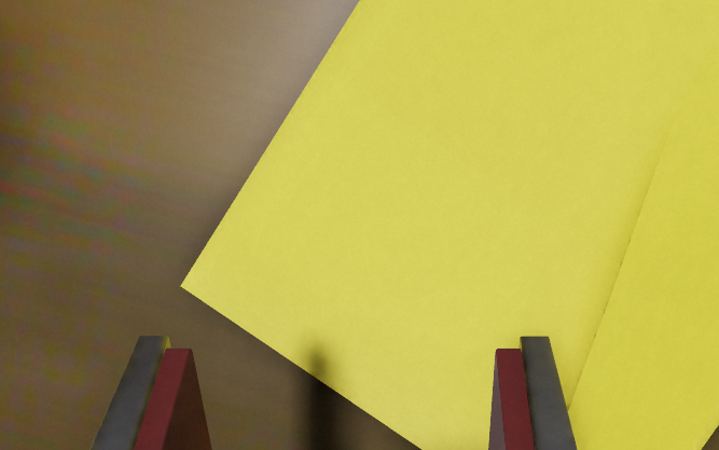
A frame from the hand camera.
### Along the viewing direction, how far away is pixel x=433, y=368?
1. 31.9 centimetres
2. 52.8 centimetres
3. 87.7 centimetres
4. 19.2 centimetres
4.

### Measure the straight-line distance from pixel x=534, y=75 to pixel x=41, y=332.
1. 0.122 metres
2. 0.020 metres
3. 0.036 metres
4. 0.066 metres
1.

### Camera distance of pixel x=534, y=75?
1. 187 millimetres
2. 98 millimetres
1.

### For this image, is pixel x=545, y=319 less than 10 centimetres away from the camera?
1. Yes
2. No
2.

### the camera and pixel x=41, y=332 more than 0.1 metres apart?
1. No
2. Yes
2.

